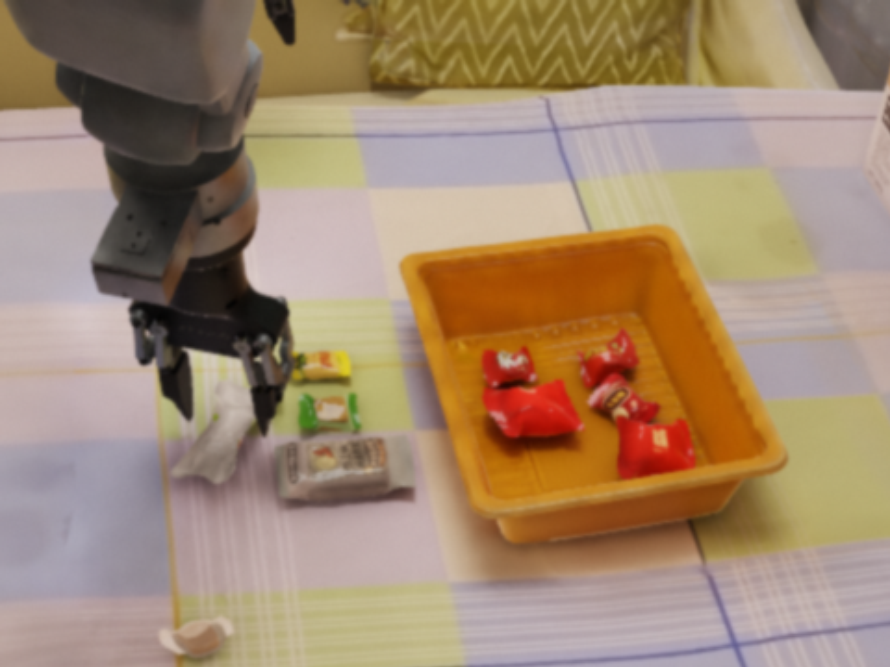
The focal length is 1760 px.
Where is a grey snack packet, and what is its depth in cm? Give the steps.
Pixel: (336, 465)
Edge pixels: (276, 472), (413, 463)
Size in the image = √((413 − 276)² + (472 − 463)²) = 137 px
Physical size ≈ 8.7 cm
Depth = focal length × physical size / size in the image = 1760 × 8.7 / 137 = 111.8 cm
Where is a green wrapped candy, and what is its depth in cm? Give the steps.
Pixel: (330, 417)
Edge pixels: (300, 412), (357, 412)
Size in the image = 357 − 300 = 57 px
Physical size ≈ 3.8 cm
Depth = focal length × physical size / size in the image = 1760 × 3.8 / 57 = 117.3 cm
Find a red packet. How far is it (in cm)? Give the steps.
Pixel: (553, 415)
Edge pixels: (491, 414), (572, 405)
Size in the image = √((572 − 491)² + (414 − 405)²) = 81 px
Physical size ≈ 5.6 cm
Depth = focal length × physical size / size in the image = 1760 × 5.6 / 81 = 121.7 cm
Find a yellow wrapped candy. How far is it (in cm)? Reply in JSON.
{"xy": [340, 362], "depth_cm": 122.1}
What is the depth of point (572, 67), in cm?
210.1
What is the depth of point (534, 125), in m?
1.479
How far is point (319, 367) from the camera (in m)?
1.210
